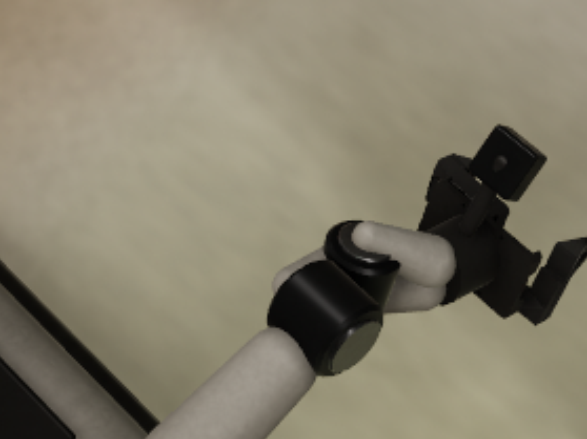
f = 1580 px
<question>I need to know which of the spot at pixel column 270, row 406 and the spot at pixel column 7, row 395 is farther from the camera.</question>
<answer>spot at pixel column 7, row 395</answer>
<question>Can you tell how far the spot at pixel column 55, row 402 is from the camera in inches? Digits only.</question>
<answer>55.1</answer>
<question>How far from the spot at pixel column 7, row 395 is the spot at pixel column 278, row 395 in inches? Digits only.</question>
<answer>15.8</answer>
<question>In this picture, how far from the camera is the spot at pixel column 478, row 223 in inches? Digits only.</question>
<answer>45.5</answer>
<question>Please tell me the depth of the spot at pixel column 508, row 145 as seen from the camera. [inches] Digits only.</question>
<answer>44.4</answer>
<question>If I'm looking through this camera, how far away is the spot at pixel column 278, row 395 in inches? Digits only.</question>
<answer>42.3</answer>
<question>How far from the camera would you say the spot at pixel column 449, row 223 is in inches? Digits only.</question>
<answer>46.2</answer>
